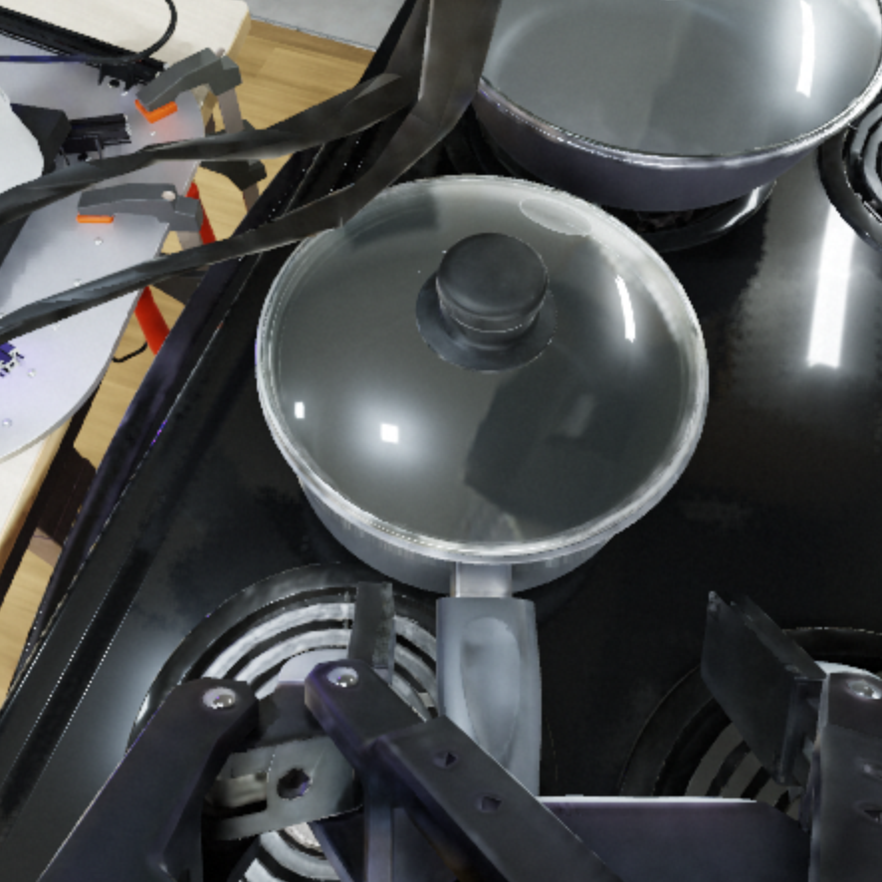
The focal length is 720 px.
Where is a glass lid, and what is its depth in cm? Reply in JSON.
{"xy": [460, 313], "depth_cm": 26.6}
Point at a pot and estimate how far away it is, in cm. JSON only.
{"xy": [496, 644], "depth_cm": 26.1}
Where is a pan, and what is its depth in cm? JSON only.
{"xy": [687, 192], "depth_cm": 40.4}
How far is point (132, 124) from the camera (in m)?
0.62
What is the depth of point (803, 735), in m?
0.12
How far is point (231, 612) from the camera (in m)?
0.34
